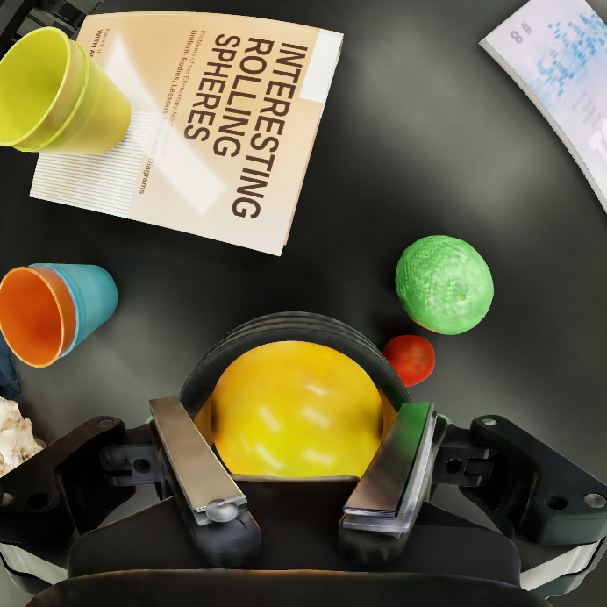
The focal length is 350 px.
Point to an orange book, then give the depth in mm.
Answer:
[253,89], 223 mm

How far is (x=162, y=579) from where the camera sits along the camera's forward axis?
0.063 feet

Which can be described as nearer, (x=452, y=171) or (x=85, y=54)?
(x=85, y=54)

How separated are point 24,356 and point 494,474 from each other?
308mm

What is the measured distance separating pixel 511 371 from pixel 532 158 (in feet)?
0.715

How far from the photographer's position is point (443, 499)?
350 millimetres

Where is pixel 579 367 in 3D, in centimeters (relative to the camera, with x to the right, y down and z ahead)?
(32.5, 7.7, 31.3)

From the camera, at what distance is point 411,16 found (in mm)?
239

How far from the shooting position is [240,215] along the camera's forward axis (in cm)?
24.3

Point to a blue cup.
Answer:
(89, 306)

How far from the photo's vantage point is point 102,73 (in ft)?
0.535

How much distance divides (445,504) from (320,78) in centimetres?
46.5

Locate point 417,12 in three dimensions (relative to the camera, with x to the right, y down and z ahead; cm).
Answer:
(11.1, -27.9, 23.8)

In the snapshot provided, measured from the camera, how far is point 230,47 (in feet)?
0.702

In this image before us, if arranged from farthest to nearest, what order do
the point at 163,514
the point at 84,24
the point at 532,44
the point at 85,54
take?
the point at 532,44 > the point at 84,24 > the point at 85,54 > the point at 163,514

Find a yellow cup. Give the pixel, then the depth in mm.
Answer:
(104,124), 186 mm

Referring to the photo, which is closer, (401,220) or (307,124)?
(307,124)

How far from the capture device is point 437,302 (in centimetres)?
22.7

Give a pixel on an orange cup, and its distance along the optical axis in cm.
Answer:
(45,317), 25.1 cm

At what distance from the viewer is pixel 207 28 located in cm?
20.9

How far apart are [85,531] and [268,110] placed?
262 millimetres

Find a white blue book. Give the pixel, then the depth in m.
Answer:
(563, 25), 0.215 m

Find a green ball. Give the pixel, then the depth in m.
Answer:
(446, 267), 0.224 m
